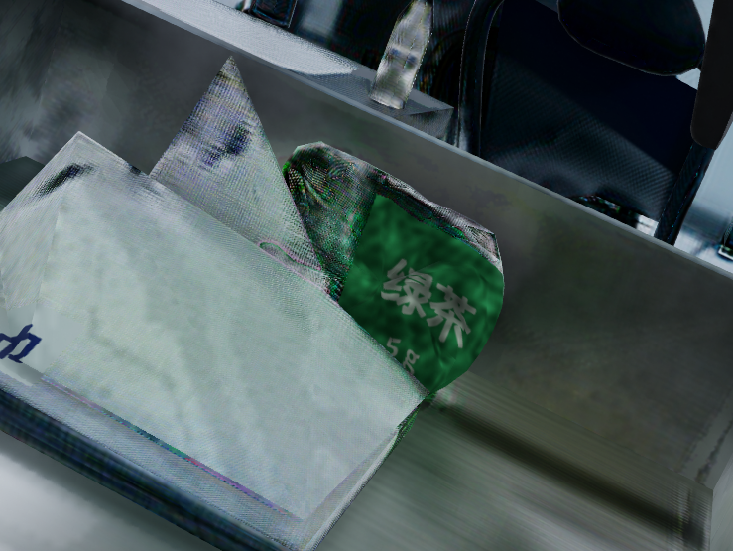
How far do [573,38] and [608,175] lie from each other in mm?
244

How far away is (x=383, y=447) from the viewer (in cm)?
38.4

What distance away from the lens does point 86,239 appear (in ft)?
1.229

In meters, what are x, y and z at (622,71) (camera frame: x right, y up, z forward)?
(0.435, 0.346, 2.041)

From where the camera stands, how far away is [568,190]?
2078 millimetres

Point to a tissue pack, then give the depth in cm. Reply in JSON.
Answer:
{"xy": [68, 338], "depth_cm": 34.9}

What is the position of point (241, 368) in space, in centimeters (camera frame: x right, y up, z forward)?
(-3.6, -2.7, 35.5)

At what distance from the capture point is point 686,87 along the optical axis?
2034mm

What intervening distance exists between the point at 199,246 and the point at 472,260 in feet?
0.313

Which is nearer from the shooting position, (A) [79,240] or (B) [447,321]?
(A) [79,240]

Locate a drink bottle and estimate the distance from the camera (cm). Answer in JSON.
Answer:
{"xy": [411, 37], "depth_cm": 187.4}

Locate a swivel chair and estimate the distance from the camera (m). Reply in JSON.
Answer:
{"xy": [603, 84], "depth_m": 2.047}

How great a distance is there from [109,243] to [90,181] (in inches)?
1.09

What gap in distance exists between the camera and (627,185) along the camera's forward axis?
81.38 inches

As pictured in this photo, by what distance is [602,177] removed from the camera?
2.069 metres

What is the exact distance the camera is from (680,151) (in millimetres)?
2050

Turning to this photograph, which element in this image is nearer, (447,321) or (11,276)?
(11,276)

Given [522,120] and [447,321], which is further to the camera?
[522,120]

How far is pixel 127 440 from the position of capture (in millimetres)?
332

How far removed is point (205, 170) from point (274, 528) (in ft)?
0.437
